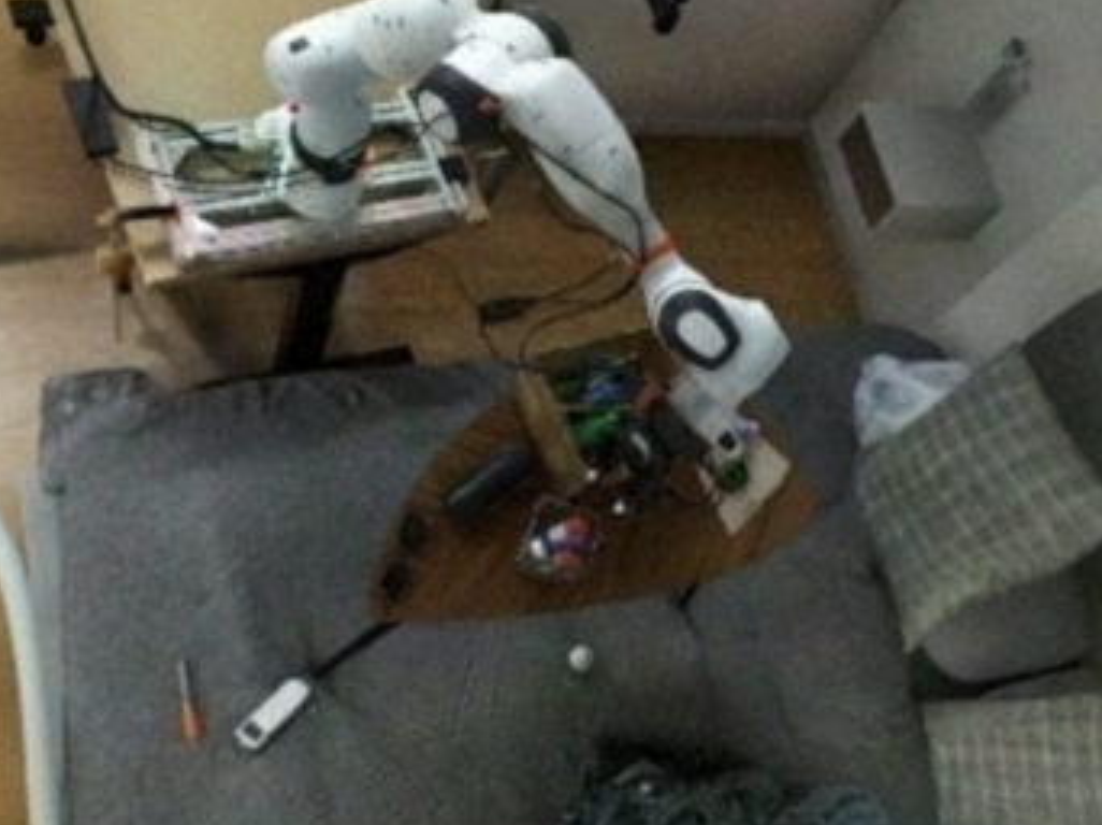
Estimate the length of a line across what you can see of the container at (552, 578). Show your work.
Actual span: about 11.9 cm
Edge pixels: (547, 581), (573, 503)
Span in the image = sqrt((573 - 547)^2 + (581 - 503)^2) = 82 px
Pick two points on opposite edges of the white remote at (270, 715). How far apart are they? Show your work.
Actual span: about 13.9 cm
Edge pixels: (241, 743), (305, 683)
Span in the image = sqrt((305 - 241)^2 + (743 - 683)^2) = 88 px
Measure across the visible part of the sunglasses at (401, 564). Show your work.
Actual span: about 13.0 cm
Edge pixels: (388, 599), (421, 516)
Span in the image = sqrt((421 - 388)^2 + (599 - 516)^2) = 89 px
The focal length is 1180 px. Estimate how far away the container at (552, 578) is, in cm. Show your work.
Distance from the camera = focal length * actual span / span in the image = 1180 * 11.9 / 82 = 171.2 cm
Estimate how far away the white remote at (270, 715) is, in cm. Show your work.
Distance from the camera = focal length * actual span / span in the image = 1180 * 13.9 / 88 = 186.4 cm
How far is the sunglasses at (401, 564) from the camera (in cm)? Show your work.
Distance from the camera = focal length * actual span / span in the image = 1180 * 13.0 / 89 = 172.4 cm
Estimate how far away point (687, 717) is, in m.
2.201
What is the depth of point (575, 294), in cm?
308.2
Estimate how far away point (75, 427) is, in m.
2.044
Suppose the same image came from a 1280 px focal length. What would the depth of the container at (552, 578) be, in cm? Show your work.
Distance from the camera = focal length * actual span / span in the image = 1280 * 11.9 / 82 = 185.8 cm
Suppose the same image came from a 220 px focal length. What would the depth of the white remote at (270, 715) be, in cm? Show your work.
Distance from the camera = focal length * actual span / span in the image = 220 * 13.9 / 88 = 34.8 cm
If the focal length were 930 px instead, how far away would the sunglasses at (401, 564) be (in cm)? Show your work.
Distance from the camera = focal length * actual span / span in the image = 930 * 13.0 / 89 = 135.8 cm
